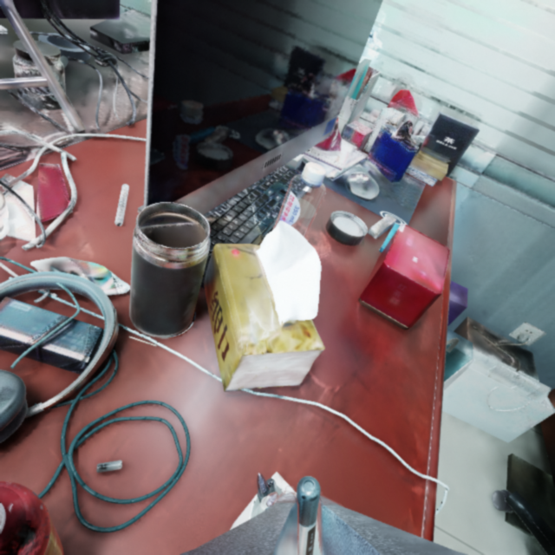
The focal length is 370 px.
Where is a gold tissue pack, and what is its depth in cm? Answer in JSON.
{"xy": [234, 329], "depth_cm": 40.0}
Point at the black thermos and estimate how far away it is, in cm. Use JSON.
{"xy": [169, 286], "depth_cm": 39.5}
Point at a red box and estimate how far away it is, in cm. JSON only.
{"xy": [422, 273], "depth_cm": 57.0}
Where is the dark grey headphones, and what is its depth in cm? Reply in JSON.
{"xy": [9, 384], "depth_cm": 32.7}
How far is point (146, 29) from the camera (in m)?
1.189
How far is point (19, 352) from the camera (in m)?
0.388
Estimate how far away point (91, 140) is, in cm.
71.5
